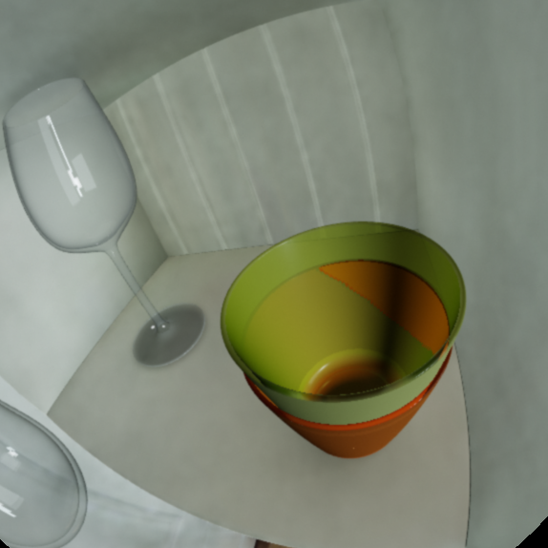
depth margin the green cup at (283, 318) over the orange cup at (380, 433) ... 5.0 centimetres
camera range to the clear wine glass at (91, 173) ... 12.5 centimetres
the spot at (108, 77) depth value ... 15.5 centimetres
